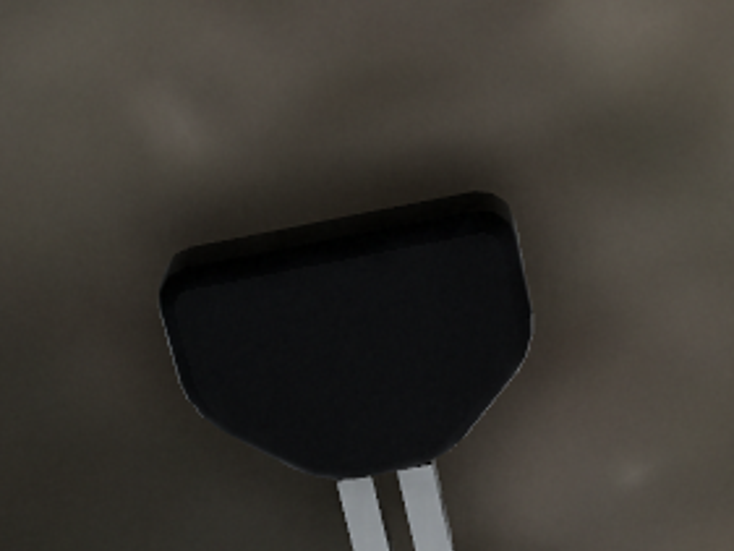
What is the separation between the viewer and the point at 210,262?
0.203 m

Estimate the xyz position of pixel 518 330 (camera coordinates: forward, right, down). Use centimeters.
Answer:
(20.4, 1.6, 0.6)

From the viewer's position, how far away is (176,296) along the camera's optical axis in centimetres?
20.3

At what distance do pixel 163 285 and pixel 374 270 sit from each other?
0.91 inches

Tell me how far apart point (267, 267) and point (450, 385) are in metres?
0.024

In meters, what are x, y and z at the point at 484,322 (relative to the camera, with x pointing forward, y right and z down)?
(0.204, 0.013, 0.005)

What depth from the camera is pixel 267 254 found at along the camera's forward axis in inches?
7.97

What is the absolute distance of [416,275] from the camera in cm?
20.2

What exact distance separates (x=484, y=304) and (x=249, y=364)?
0.087 ft

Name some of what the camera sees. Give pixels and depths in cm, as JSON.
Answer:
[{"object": "black rounded block", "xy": [301, 372], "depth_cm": 20.6}]

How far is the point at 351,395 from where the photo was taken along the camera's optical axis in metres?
0.207

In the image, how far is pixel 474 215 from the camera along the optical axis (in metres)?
0.200

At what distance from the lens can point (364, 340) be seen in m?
0.205

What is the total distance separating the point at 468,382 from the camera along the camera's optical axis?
20.6cm
